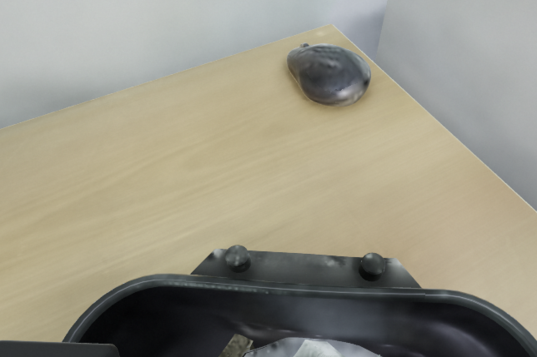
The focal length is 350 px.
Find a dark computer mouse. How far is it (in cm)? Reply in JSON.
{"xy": [346, 82], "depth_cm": 43.2}
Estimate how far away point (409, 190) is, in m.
0.372
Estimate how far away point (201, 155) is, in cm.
40.7
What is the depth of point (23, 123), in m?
0.444
